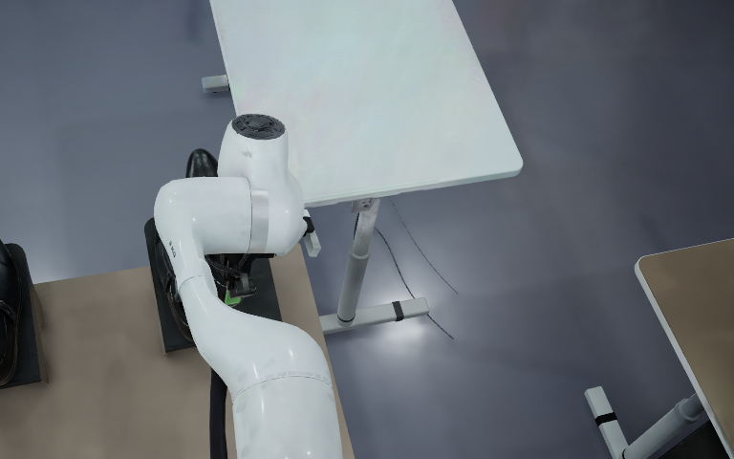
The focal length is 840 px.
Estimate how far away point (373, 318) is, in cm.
260.2
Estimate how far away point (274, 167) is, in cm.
105.0
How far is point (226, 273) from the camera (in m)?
1.263
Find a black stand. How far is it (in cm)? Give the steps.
Position in the image: (32, 352)
Opposite edges: (24, 384), (27, 262)
Size in the image = sqrt((27 - 24)^2 + (384 - 262)^2) = 122 px
Real size: about 21.6 cm
Distance from the camera = focal length * real size / size in the image = 840 * 21.6 / 122 = 148.7 cm
